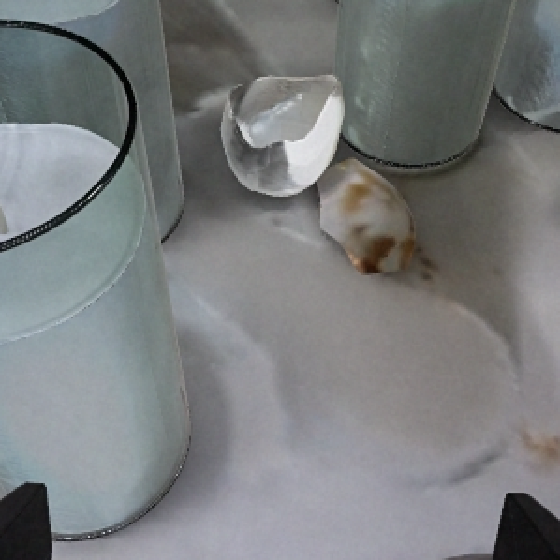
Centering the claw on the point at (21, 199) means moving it 0.063 m left and 0.012 m up.
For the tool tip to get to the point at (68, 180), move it 0.052 m left, 0.016 m up and 0.091 m forward.
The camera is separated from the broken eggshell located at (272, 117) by 0.346 m.
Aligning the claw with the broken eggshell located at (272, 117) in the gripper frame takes 0.010 m left and 0.014 m down.
